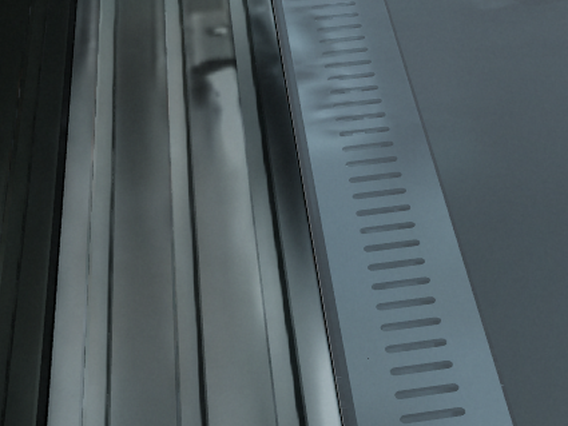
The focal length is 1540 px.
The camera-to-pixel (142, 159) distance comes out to 60.9 cm.
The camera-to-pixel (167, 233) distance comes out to 56.6 cm.
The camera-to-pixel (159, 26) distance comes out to 70.1 cm.
